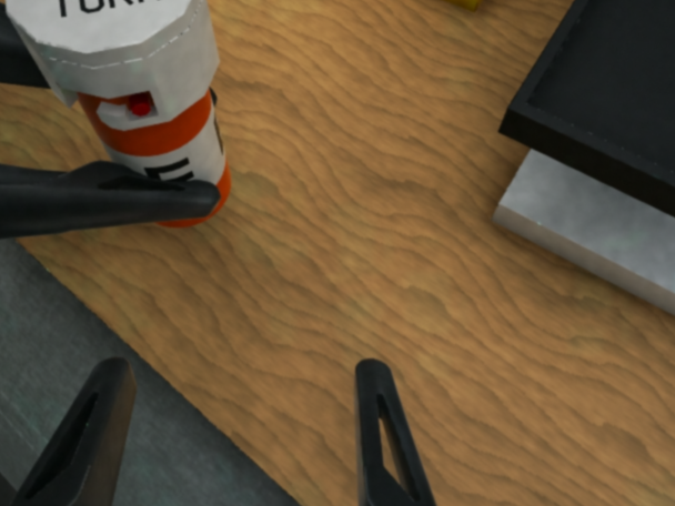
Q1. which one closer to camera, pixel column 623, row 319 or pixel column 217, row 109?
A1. pixel column 623, row 319

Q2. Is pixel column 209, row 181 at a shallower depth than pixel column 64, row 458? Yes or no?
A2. no

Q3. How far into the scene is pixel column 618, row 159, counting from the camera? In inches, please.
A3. 4.8

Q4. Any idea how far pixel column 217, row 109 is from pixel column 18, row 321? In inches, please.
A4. 4.3

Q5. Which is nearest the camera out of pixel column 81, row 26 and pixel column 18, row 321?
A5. pixel column 81, row 26

